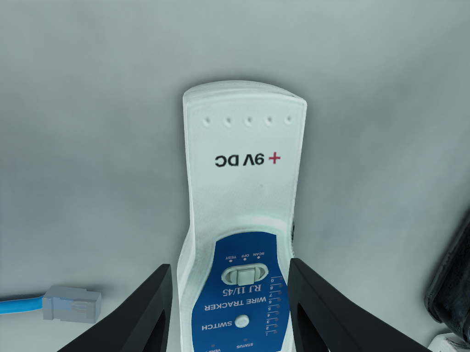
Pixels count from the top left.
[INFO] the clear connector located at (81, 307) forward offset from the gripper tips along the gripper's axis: 1.4 centimetres
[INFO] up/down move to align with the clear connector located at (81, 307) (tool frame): Down by 2.9 centimetres
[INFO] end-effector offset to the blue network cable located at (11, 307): Left by 9.2 centimetres, down by 2.8 centimetres and forward by 1.4 centimetres
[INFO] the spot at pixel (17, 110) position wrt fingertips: Left by 7.2 centimetres, up by 5.3 centimetres and forward by 2.5 centimetres
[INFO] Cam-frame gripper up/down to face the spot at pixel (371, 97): Up
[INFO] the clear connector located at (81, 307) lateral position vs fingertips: Left by 6.3 centimetres
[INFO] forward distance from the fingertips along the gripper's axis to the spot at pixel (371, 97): 5.1 centimetres
